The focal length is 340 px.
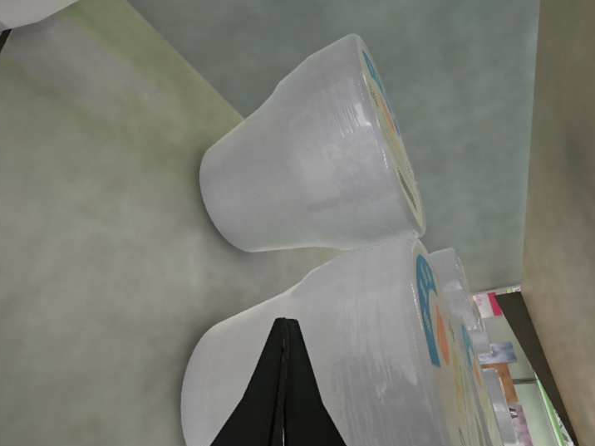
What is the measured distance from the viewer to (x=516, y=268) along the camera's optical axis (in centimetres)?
91.5

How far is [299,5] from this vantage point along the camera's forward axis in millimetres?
271

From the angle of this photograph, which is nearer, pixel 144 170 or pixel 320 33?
pixel 144 170

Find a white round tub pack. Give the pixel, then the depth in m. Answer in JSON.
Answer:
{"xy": [342, 112], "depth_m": 0.180}

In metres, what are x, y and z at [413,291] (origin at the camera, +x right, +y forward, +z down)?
(0.043, 0.129, 0.026)

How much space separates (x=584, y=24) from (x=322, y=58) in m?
0.165

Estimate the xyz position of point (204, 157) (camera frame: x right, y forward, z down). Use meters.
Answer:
(-0.071, 0.261, -0.050)

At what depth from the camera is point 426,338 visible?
0.414ft

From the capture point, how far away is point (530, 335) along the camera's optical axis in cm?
98.9

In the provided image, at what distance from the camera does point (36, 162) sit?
155mm

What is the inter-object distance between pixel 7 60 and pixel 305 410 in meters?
0.197

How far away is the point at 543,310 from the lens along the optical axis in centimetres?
72.3

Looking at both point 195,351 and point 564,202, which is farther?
point 564,202

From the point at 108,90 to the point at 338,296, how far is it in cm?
18.1

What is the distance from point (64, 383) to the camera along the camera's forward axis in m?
0.139

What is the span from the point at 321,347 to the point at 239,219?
12.8 cm

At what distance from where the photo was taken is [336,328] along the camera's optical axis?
0.133 meters

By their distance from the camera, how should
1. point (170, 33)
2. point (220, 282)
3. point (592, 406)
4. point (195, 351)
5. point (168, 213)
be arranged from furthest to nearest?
point (592, 406) > point (170, 33) > point (220, 282) > point (168, 213) > point (195, 351)
